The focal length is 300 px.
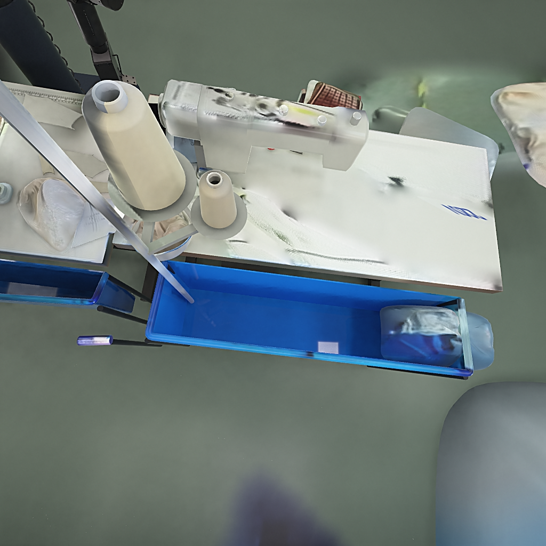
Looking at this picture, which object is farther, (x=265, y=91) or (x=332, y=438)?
(x=265, y=91)

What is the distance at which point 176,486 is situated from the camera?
4.599ft

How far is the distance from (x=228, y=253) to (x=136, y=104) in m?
0.52

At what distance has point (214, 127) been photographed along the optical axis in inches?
30.71

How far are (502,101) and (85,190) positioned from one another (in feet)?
5.98

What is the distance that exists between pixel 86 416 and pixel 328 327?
3.960 feet

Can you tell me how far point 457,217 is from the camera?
1.03 meters

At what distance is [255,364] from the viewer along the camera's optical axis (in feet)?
5.15

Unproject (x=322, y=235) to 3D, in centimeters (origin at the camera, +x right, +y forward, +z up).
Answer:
(15.6, 96.3, 11.9)

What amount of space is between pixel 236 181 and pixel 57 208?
504mm

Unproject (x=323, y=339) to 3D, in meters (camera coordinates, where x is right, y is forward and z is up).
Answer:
(0.205, 1.241, -0.271)

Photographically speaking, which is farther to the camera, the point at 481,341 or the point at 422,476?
the point at 422,476

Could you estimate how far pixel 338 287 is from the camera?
1.01 metres

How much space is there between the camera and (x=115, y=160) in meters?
0.48

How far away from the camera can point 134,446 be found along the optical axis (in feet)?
4.67

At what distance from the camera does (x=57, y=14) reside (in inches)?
77.41

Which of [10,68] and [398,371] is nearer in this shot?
[398,371]
